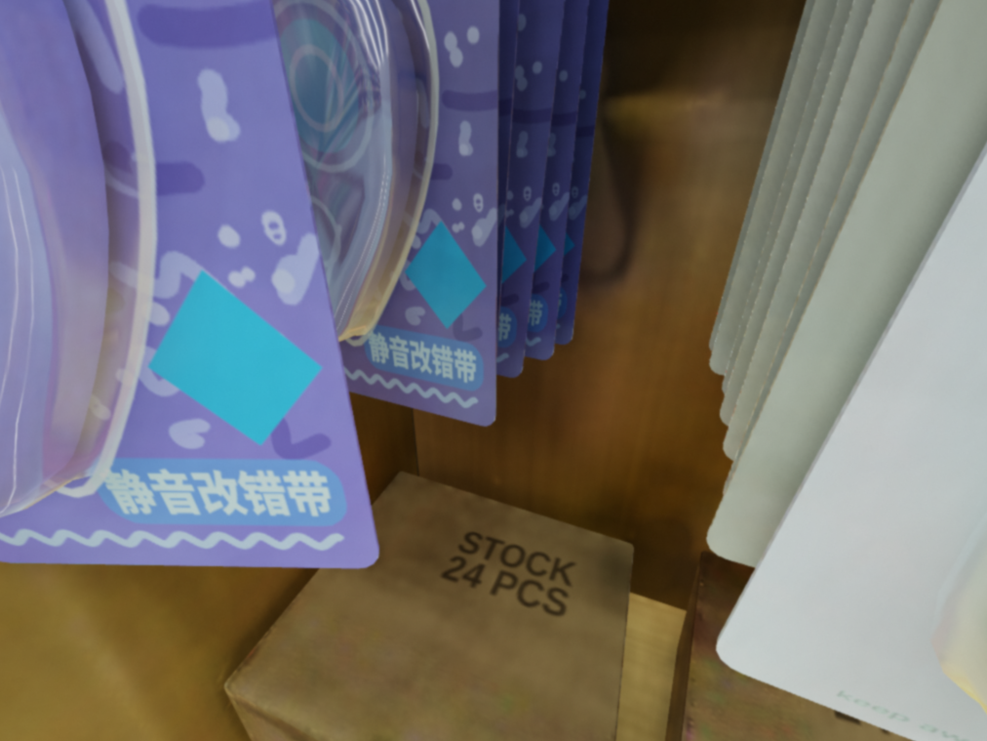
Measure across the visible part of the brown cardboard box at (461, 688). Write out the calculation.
Real size ~ 15.3 cm
Endpoints: (270, 628), (616, 737)
Size in the image = sqrt((616 - 270)**2 + (737 - 628)**2) = 363 px
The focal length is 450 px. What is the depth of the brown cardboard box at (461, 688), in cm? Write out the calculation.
Depth = focal length * real size / size in the image = 450 * 15.3 / 363 = 19.0 cm
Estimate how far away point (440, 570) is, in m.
0.236
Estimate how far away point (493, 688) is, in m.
0.187
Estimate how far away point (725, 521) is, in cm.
7.5
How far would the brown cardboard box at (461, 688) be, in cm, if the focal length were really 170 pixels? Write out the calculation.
Depth = focal length * real size / size in the image = 170 * 15.3 / 363 = 7.2 cm
